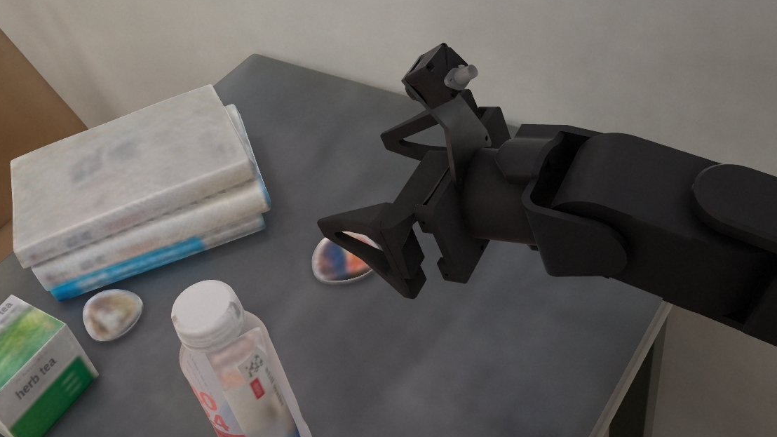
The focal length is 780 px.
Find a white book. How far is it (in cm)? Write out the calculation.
Position in the image: (67, 207)
Edge pixels: (12, 216), (235, 127)
Size in pixels = √((235 - 12)² + (216 - 127)²) = 240 px
Physical size ≈ 23.2 cm
Depth = focal length · physical size / size in pixels = 780 · 23.2 / 240 = 75.4 cm
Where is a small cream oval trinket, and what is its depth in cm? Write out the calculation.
Position in the image: (118, 316)
Edge pixels: (87, 331), (138, 296)
Size in pixels = √((138 - 87)² + (331 - 296)²) = 62 px
Physical size ≈ 5.6 cm
Depth = focal length · physical size / size in pixels = 780 · 5.6 / 62 = 70.5 cm
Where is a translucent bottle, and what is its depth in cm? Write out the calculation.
Position in the image: (250, 370)
Edge pixels: (215, 431), (292, 391)
Size in pixels = √((292 - 215)² + (431 - 391)²) = 87 px
Physical size ≈ 5.6 cm
Depth = focal length · physical size / size in pixels = 780 · 5.6 / 87 = 50.2 cm
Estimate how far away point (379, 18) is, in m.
0.862
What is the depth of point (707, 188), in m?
0.392
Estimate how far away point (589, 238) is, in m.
0.413
